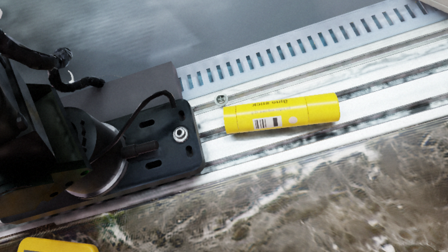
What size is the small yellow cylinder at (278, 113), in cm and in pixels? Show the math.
True size ≈ 10.0 cm
Opposite edges: (223, 120), (339, 106)
Size in pixels = √((339 − 223)² + (120 − 106)²) = 117 px
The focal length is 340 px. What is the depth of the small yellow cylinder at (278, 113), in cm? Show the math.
Depth = focal length × true size / size in pixels = 340 × 10.0 / 117 = 29.1 cm
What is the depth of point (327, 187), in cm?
29.2
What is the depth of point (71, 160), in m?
0.24
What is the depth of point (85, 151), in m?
0.26
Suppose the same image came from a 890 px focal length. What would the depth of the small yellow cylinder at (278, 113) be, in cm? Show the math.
Depth = focal length × true size / size in pixels = 890 × 10.0 / 117 = 76.1 cm
